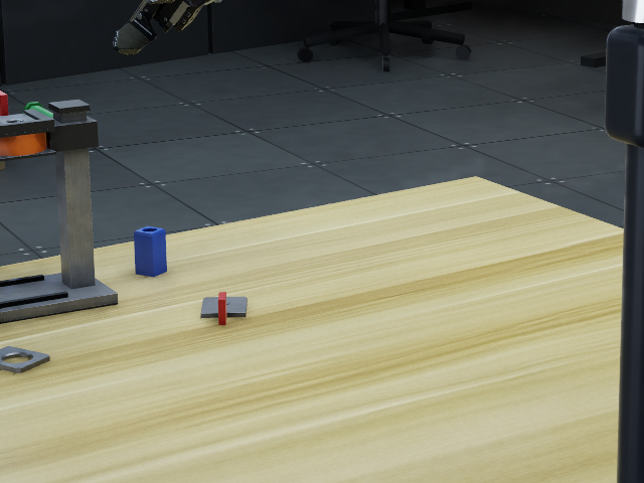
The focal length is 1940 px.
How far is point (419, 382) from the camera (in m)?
1.70
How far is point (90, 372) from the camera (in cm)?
174.2
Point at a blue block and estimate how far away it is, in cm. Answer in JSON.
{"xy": [148, 255], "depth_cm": 201.9}
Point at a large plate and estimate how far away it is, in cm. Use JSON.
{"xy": [16, 353], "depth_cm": 178.1}
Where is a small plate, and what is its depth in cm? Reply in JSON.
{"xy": [211, 308], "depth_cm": 190.0}
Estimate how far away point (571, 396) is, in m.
1.66
